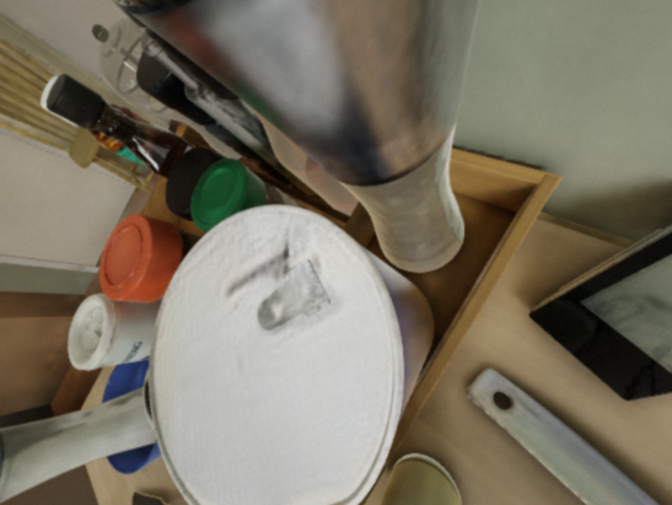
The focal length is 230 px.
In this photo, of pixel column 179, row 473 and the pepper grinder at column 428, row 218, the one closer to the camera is pixel column 179, row 473.
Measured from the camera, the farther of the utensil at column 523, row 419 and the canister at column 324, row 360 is the utensil.
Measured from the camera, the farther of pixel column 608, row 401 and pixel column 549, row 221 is pixel column 549, row 221.
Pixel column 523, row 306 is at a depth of 0.156 m.
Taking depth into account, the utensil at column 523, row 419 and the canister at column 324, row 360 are 0.161 m apart.
